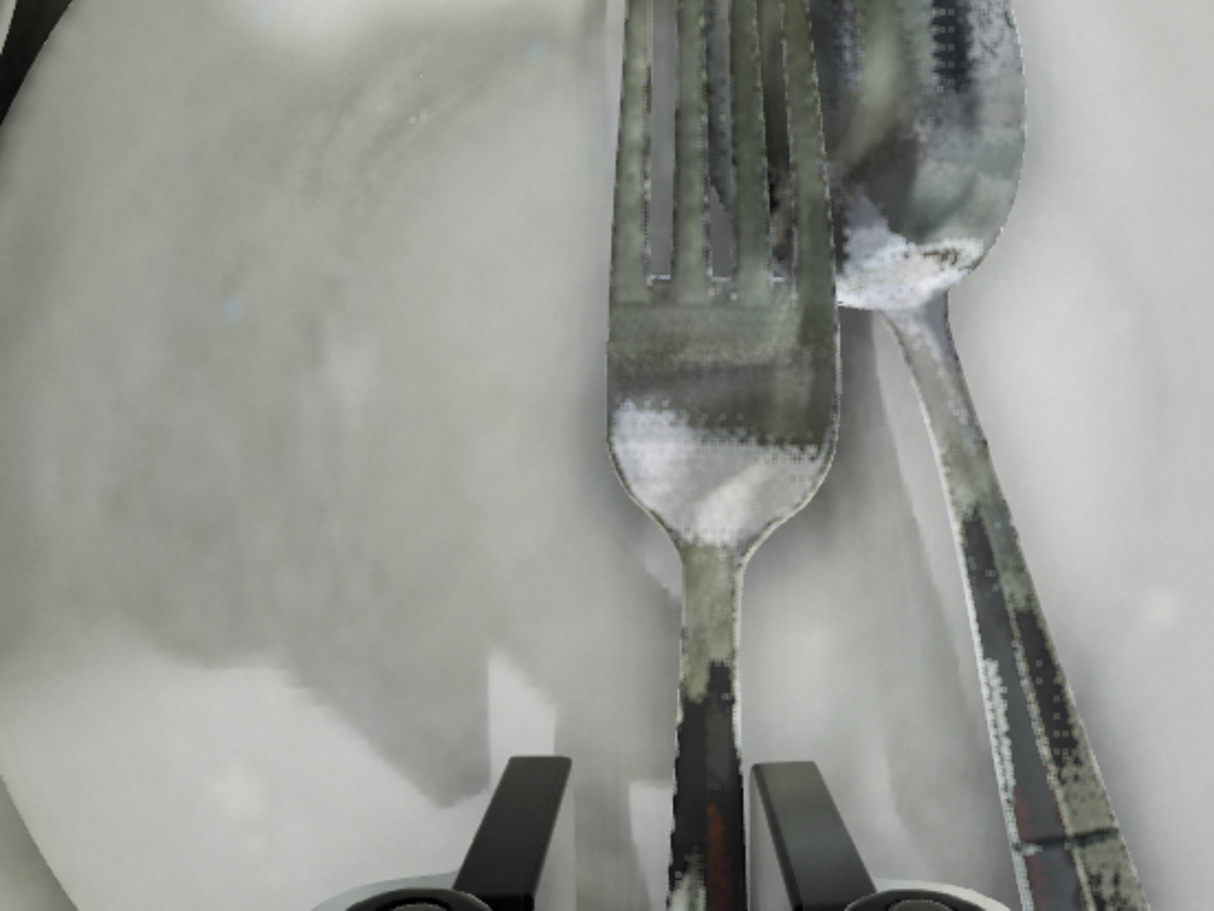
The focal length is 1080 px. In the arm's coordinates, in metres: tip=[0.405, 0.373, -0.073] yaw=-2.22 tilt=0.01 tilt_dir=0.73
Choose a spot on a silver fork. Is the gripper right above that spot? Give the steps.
Silver fork: pixel (680, 383)
Spot straight below the gripper: (663, 792)
Error right in the picture: about 0.002 m
Error up in the picture: about 0.050 m
Picture right, in the arm's axes = (cos(yaw), sin(yaw)) = (cos(-2.22), sin(-2.22)) = (-0.605, -0.797)
Picture up, in the arm's axes = (-sin(yaw), cos(yaw)) = (0.797, -0.605)
Move = error right * picture right + error up * picture up = 0.002 * (-0.605, -0.797) + 0.050 * (0.797, -0.605) = (0.039, -0.032) m
Target = tip + move = (0.405, 0.373) + (0.039, -0.032) = (0.444, 0.341) m
Distance to move = sqrt(0.039^2 + (-0.032)^2) = 0.050 m
Lined up (within 0.02 m)? 0.050 >= 0.02, so no
